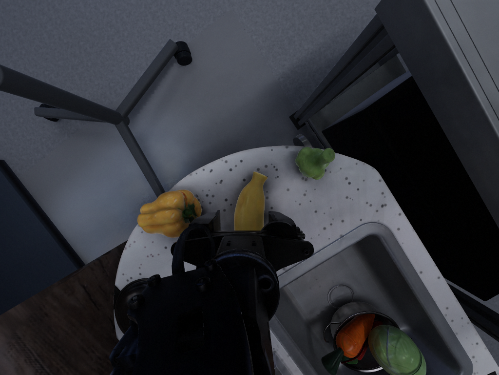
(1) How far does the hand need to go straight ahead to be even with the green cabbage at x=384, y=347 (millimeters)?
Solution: 22 mm.
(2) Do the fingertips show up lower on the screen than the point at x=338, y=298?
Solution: No.
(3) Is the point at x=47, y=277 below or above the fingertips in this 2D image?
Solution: Below.
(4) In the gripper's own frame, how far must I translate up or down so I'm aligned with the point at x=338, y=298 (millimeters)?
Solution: 155 mm down.
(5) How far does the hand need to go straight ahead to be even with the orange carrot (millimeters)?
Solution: 32 mm.
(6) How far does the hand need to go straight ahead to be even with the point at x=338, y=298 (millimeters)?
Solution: 88 mm.
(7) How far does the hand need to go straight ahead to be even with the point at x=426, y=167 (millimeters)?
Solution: 152 mm.
